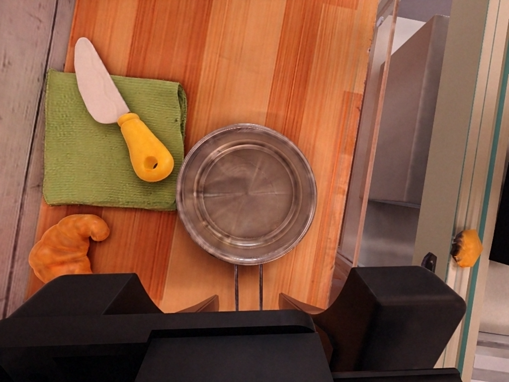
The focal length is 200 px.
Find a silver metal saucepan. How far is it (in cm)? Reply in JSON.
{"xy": [258, 210], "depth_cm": 16.9}
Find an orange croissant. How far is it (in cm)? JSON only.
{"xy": [66, 240], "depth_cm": 14.6}
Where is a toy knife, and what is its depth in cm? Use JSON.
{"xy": [91, 85], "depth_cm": 15.2}
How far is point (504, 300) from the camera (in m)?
0.23
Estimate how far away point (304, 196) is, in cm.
15.6
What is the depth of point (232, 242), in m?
0.17
